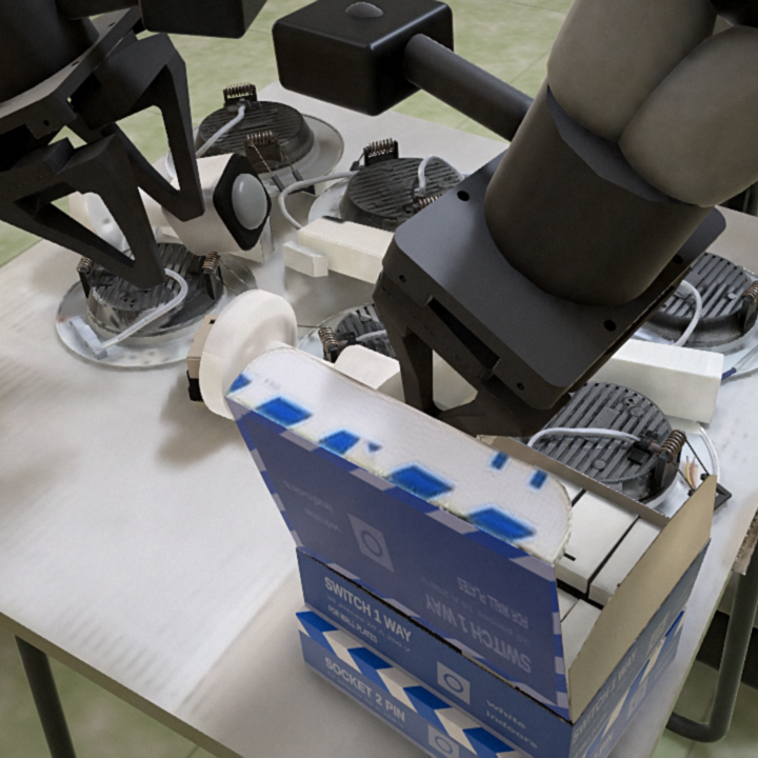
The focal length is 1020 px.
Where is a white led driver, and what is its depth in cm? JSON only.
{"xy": [316, 245], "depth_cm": 56.8}
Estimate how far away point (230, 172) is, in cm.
57.5
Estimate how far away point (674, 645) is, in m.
0.402
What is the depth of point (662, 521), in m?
0.382
